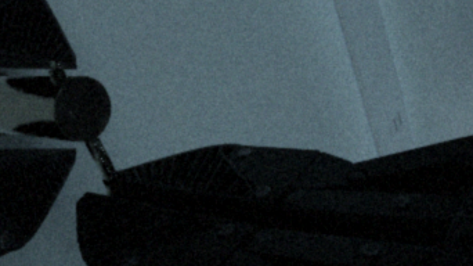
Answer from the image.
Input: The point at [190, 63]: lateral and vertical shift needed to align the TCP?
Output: 32 mm to the right, 23 mm up
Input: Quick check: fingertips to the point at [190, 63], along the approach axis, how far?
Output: approximately 95 mm
